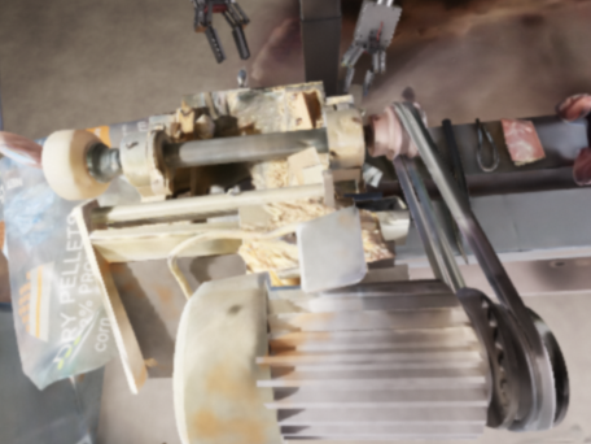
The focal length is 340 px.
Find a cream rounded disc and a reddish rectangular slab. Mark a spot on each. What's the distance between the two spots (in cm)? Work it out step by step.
Cream rounded disc: pixel (64, 157), depth ≈ 56.7 cm
Reddish rectangular slab: pixel (526, 143), depth ≈ 88.9 cm
Offset across the image ≈ 101.4 cm
Depth offset = 88.9 - 56.7 = 32.2 cm
Distance = sqrt(offset across the image^2 + depth offset^2) = sqrt(101.4^2 + 32.2^2) = 106.4 cm
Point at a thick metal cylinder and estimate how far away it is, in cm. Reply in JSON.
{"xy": [208, 152], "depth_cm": 59.0}
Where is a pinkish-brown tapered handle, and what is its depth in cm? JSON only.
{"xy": [16, 149], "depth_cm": 70.3}
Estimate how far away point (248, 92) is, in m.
0.736
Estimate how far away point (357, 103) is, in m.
0.872
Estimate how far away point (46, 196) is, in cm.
87.9
